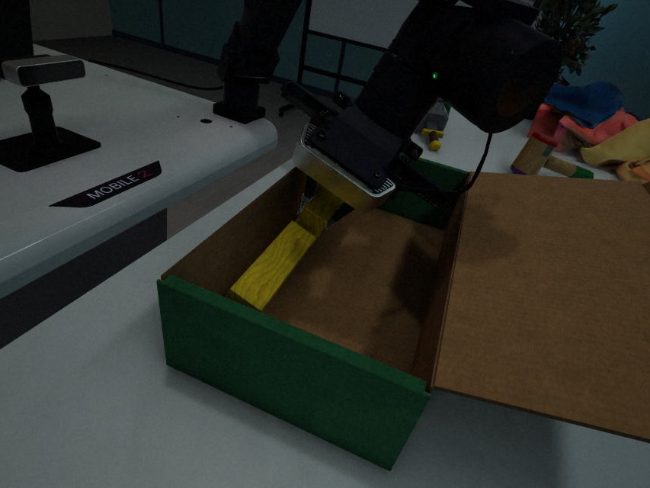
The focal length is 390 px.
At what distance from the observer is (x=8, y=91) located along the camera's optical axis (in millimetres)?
622

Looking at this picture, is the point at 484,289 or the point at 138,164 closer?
the point at 484,289

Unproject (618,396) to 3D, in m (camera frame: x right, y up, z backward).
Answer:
(0.137, -0.071, -0.184)

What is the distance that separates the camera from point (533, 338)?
219 millimetres

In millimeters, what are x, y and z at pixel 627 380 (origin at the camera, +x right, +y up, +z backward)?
(147, -66, -192)

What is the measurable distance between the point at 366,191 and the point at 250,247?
0.13 m

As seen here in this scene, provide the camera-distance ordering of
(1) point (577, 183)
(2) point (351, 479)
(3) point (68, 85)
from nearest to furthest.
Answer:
(2) point (351, 479) → (1) point (577, 183) → (3) point (68, 85)

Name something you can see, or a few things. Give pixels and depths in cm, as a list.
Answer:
- mallet (542, 152): 64.4 cm
- blue cloth (574, 101): 84.5 cm

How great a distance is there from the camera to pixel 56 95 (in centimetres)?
63.9

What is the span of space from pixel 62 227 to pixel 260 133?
1.195ft

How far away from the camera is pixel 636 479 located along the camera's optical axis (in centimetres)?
26.3

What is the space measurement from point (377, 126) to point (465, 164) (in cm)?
44.2

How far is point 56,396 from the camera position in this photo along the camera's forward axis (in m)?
0.24

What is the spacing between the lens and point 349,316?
33.7 cm

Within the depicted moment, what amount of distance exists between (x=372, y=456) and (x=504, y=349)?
0.10m

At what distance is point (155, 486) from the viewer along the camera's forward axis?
21.3 centimetres

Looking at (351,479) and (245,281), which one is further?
(245,281)

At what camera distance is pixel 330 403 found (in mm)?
226
